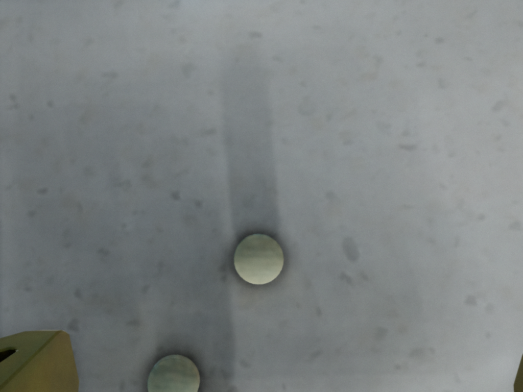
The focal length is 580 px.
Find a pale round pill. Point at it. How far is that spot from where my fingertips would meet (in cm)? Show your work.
Where the fingertips would meet: pixel (292, 362), depth: about 9.2 cm
Pale round pill: pixel (263, 254), depth: about 12.6 cm
Ahead = object depth - fingertip depth = 12.6 - 9.2 = 3.4 cm
Right of the fingertips: about -0.5 cm
Down from the fingertips: about -1.4 cm
Straight-line distance = sqrt(ahead^2 + right^2 + down^2) = sqrt(3.4^2 + (-0.5)^2 + (-1.4)^2) = 3.7 cm
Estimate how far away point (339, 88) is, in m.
0.134
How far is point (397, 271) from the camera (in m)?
0.132
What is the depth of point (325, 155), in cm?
13.3
